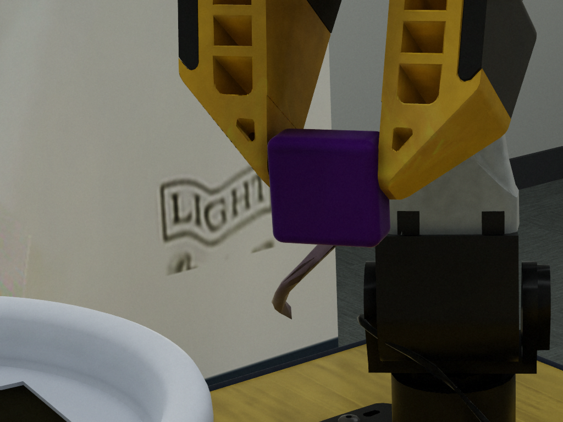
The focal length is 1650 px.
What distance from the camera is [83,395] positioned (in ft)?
1.506

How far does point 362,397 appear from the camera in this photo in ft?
3.186

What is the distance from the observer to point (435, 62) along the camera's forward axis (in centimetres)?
41.4

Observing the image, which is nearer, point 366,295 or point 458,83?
point 458,83

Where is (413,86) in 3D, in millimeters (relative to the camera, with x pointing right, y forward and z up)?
(34, 430, 32)

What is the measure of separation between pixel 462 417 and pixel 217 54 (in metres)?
0.406

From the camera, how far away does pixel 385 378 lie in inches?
39.27

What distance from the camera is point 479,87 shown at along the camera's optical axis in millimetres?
411

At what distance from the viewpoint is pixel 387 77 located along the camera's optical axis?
1.375ft

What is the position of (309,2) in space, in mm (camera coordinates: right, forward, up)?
(8, 462, 58)

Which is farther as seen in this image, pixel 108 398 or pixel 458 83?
pixel 108 398

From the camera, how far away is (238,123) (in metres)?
0.436

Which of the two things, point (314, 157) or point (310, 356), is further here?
point (310, 356)

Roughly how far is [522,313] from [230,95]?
1.284 feet

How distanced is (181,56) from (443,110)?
74 mm

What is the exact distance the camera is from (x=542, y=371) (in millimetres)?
999

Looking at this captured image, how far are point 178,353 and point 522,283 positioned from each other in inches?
14.41
